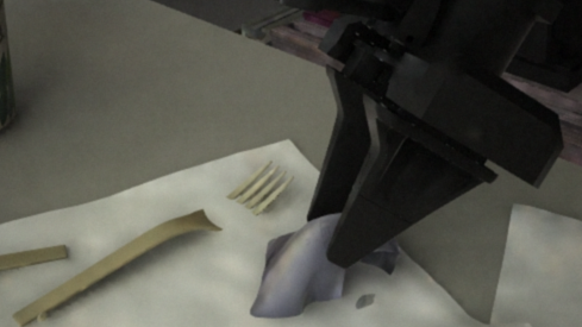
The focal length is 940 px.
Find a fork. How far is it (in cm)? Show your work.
Position in the image: (154, 236)
Endpoints: (14, 312), (208, 219)
Size in the image = √((208 − 14)² + (312 − 219)²) = 215 px
Actual size ≈ 9.8 cm
Depth = focal length × actual size ÷ size in the image = 940 × 9.8 ÷ 215 = 42.8 cm
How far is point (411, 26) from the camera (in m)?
0.384
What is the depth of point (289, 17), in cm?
77.8
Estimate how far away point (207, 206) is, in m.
0.482
